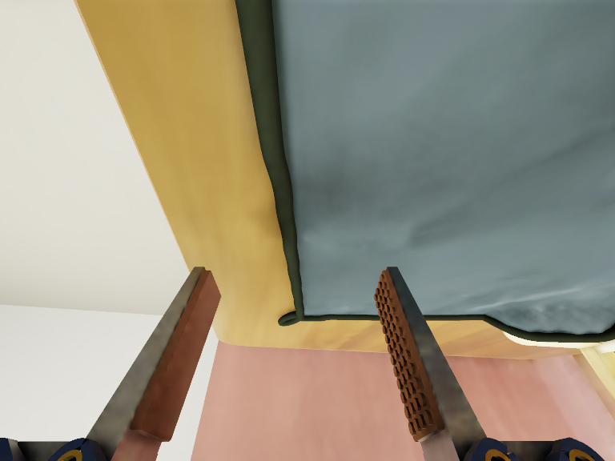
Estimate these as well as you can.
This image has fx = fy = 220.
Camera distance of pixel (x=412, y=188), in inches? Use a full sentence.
Seen from the camera, pixel (x=412, y=188) lies at a depth of 3.5 in.

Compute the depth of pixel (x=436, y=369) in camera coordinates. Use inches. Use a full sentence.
From the lens, pixel (x=436, y=369) is about 2.6 in away.

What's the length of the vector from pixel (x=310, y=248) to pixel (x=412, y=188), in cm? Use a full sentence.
The straight-line distance between pixel (x=310, y=248) and pixel (x=412, y=188) is 6.0 cm.

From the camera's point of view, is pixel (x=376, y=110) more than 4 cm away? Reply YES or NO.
YES

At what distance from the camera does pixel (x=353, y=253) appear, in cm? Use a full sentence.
The depth of pixel (x=353, y=253) is 12.7 cm.

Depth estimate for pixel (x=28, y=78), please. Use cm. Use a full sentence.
The range from the camera to pixel (x=28, y=78) is 70.8 cm.

